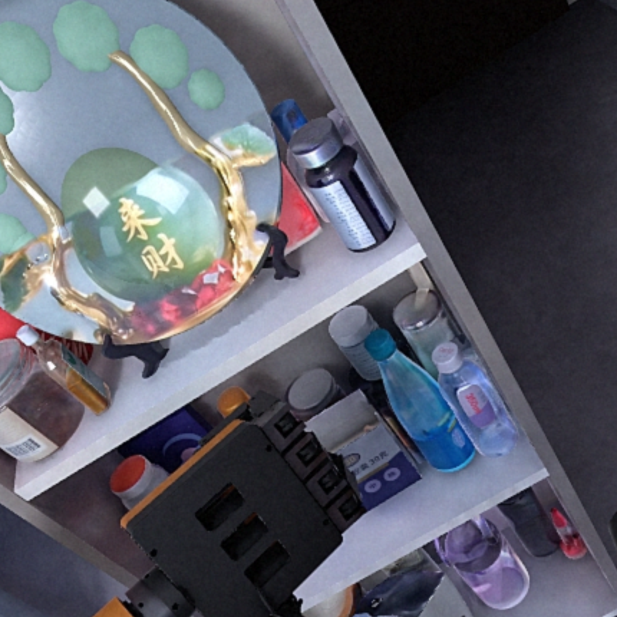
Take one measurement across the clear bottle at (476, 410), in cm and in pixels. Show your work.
Physical size ~ 5.5 cm
Endpoints: (459, 421), (500, 397)
Size in pixels = sqrt((500 - 459)**2 + (421 - 397)**2) = 48 px
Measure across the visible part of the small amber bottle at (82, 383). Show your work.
Physical size ~ 9.2 cm
Endpoints: (35, 341), (110, 408)
Size in pixels = sqrt((110 - 35)**2 + (408 - 341)**2) = 101 px
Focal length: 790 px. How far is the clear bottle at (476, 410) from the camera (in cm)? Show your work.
Distance from the camera = focal length * physical size / size in pixels = 790 * 5.5 / 48 = 90.5 cm
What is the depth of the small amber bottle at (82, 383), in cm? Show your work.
Distance from the camera = focal length * physical size / size in pixels = 790 * 9.2 / 101 = 72.0 cm
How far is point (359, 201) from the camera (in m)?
0.676
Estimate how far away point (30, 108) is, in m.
0.640
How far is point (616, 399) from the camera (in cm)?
199.5
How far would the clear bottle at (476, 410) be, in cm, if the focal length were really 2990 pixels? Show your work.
Distance from the camera = focal length * physical size / size in pixels = 2990 * 5.5 / 48 = 342.6 cm
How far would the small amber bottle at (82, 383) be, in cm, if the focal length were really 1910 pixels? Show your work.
Distance from the camera = focal length * physical size / size in pixels = 1910 * 9.2 / 101 = 174.0 cm
